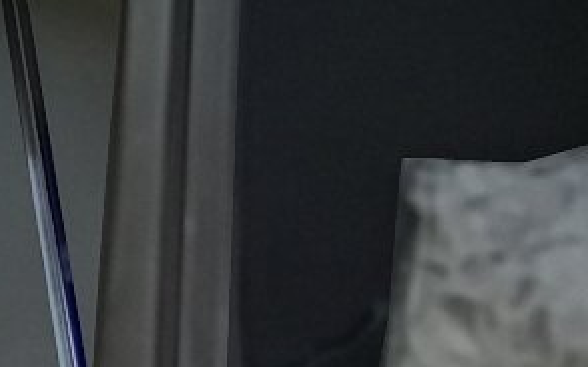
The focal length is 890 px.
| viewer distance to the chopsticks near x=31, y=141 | 446 millimetres. |
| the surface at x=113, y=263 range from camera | 236 millimetres. |
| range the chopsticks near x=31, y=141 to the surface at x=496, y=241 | 292 millimetres. |
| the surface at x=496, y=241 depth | 212 millimetres. |
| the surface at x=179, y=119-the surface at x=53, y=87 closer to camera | The surface at x=179, y=119. |
